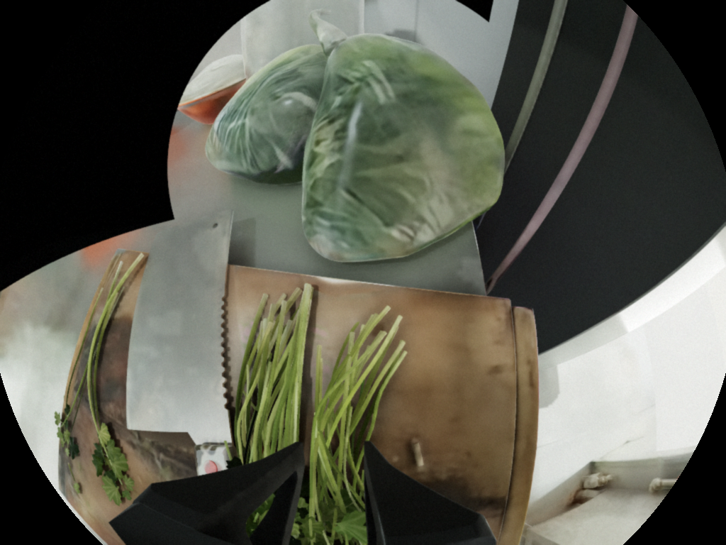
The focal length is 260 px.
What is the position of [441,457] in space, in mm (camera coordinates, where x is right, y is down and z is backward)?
(46, 109, -122)

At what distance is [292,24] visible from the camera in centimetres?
22.2

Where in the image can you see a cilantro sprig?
[139, 257]

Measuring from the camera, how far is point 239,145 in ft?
0.69

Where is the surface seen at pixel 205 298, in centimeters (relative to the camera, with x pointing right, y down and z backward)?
(-11.9, 2.0, -17.1)

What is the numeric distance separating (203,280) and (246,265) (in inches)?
1.90

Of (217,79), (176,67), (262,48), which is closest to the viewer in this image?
(176,67)

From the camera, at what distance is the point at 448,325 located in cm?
16.5

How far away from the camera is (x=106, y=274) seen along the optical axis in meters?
0.18

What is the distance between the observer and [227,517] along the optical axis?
0.109ft

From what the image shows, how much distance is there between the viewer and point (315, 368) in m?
0.15

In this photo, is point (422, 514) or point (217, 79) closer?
point (422, 514)

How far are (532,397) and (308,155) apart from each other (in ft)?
0.79

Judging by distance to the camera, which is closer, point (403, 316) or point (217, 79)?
point (403, 316)

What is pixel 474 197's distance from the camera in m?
0.20

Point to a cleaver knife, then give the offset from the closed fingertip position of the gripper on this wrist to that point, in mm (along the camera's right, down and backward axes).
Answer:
[188,376], offset (-106, -10, -43)

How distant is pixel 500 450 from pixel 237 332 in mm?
192

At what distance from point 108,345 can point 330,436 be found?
0.707 ft

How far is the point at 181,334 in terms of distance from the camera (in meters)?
0.15
